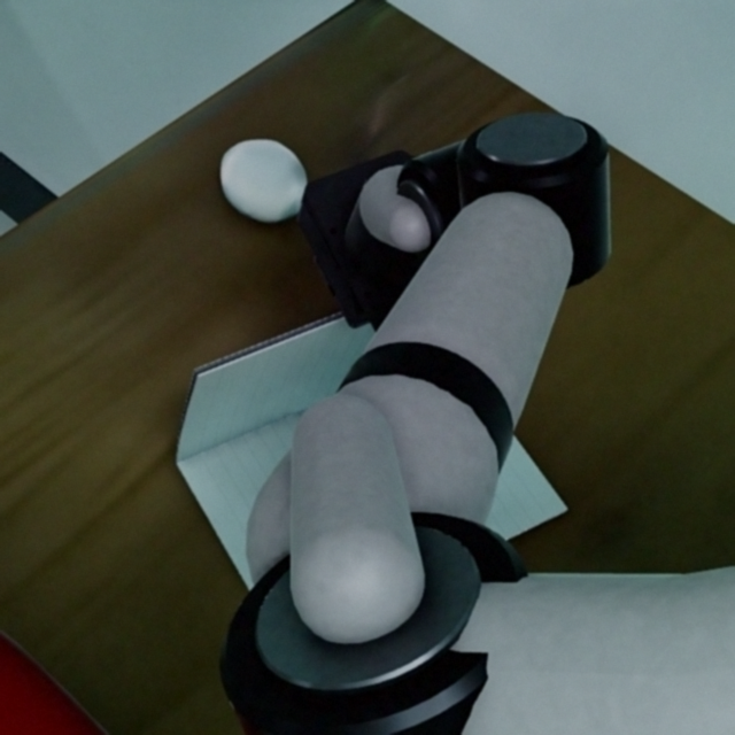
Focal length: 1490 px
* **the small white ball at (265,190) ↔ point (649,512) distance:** 357 mm
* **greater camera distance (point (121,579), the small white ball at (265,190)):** the small white ball at (265,190)
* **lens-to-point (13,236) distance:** 1083 mm
